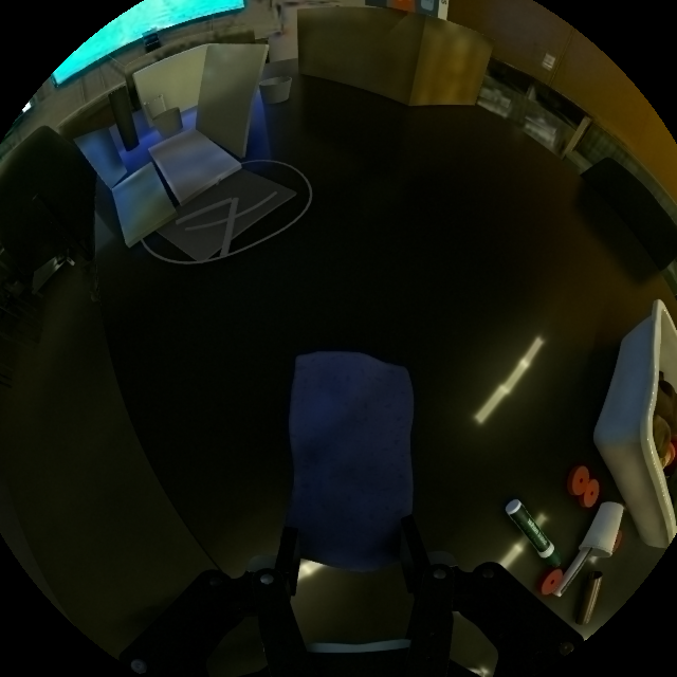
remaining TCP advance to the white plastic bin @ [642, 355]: 7.8 centimeters
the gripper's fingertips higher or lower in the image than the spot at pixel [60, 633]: higher
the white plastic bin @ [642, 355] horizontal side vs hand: right
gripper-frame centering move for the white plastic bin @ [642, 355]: 39.6 centimeters right and 6.9 centimeters up
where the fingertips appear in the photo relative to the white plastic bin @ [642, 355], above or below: below
